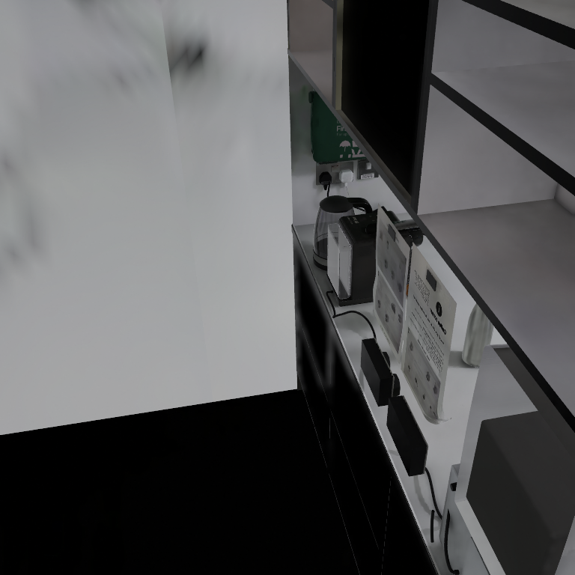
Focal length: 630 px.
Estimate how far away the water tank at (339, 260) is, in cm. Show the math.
Actual size ≈ 24.3 cm
Endpoints: (339, 224), (339, 299)
Size in the image = 299 − 224 = 75 px
Depth = focal length × actual size ÷ size in the image = 630 × 24.3 ÷ 75 = 204.1 cm
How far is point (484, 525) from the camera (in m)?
1.029
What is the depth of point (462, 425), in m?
1.614
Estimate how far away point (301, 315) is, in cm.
260.4
